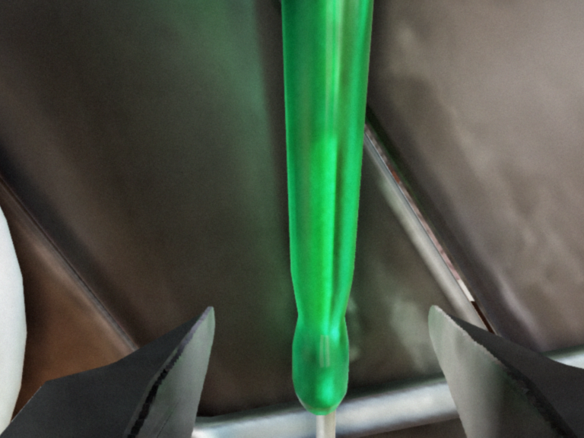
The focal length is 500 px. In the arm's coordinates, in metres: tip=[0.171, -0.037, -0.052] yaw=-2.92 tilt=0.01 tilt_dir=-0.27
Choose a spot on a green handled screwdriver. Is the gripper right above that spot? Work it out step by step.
Green handled screwdriver: pixel (329, 128)
Spot straight below the gripper: (319, 291)
Gap right in the image ≈ 0.001 m
Gap up in the image ≈ 0.032 m
Image right, in the arm's axes = (cos(yaw), sin(yaw)) = (cos(-2.92), sin(-2.92)) = (-0.976, -0.220)
Image up, in the arm's axes = (-sin(yaw), cos(yaw)) = (0.220, -0.976)
Move = gap right * image right + gap up * image up = 0.001 * (-0.976, -0.220) + 0.032 * (0.220, -0.976) = (0.006, -0.031) m
Goal = tip + move = (0.171, -0.037) + (0.006, -0.031) = (0.177, -0.068) m
Length of the move = sqrt(0.006^2 + (-0.031)^2) = 0.032 m
Lined up (within 0.02 m)? 0.032 >= 0.02, so no
